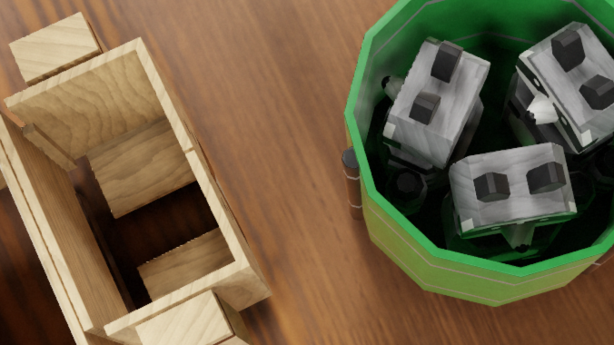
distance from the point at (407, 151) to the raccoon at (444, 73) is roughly 28 mm
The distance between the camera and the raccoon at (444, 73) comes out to 306 mm.
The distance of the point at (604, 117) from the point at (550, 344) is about 87 mm.
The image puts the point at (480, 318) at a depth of 360 mm.
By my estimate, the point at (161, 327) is 296 mm from the camera.
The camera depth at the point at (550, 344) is 357 mm.
